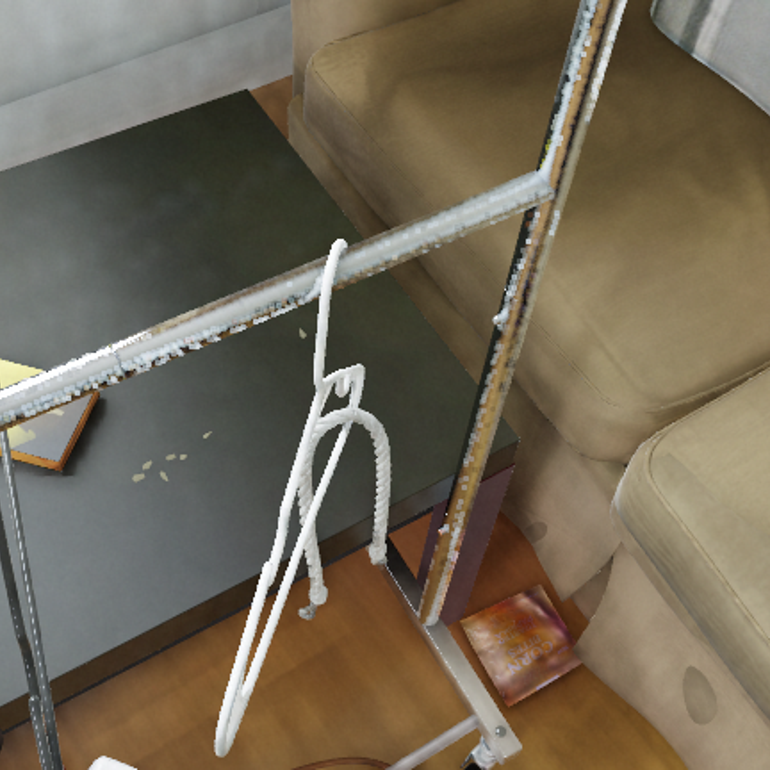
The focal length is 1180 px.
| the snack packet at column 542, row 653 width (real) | 4.7 in |
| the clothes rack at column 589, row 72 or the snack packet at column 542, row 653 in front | the clothes rack |
